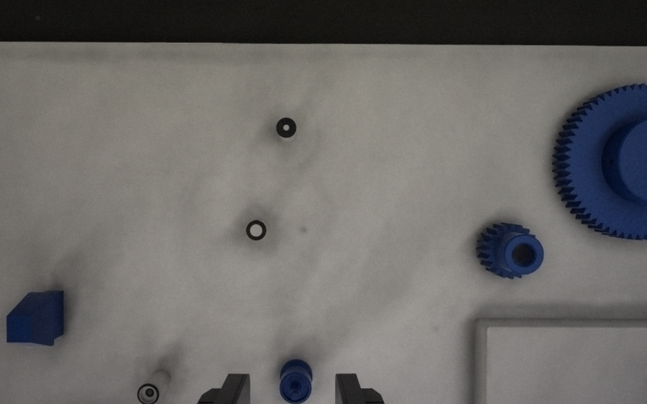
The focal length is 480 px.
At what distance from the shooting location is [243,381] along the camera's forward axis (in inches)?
5.87

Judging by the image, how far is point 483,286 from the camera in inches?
7.83

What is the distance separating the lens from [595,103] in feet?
0.63

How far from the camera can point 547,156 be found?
0.654 ft

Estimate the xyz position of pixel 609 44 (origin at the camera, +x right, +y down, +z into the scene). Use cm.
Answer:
(12.1, -6.7, 20.6)

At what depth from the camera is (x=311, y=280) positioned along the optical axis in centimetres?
19.6

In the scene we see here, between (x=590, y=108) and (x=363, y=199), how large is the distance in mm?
96

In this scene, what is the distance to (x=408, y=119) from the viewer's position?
0.20m

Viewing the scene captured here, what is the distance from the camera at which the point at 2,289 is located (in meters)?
0.19

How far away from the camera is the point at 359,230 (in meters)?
0.20

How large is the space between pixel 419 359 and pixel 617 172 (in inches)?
4.13

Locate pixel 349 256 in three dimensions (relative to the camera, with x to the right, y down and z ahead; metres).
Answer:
(0.011, 0.022, 0.197)

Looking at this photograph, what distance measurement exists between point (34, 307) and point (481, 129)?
18.7cm

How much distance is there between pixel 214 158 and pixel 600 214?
0.15 metres
